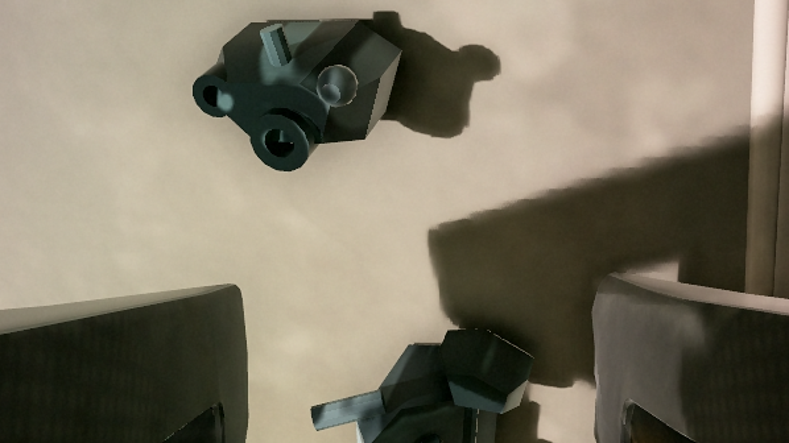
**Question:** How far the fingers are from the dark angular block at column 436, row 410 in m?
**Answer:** 0.016 m.

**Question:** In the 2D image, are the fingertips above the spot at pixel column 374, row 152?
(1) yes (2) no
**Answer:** 2

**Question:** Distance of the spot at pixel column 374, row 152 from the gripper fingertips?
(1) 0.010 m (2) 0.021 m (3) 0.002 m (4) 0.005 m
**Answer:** 2

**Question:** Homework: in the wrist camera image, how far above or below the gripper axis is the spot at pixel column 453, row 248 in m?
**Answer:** Up: 0.004 m.

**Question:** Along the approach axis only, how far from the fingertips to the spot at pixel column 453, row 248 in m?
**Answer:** 0.014 m.

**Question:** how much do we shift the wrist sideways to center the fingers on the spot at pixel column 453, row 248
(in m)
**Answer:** Right: 0.004 m.

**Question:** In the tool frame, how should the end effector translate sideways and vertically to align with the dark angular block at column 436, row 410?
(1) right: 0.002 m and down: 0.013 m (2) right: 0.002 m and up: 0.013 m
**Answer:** 1

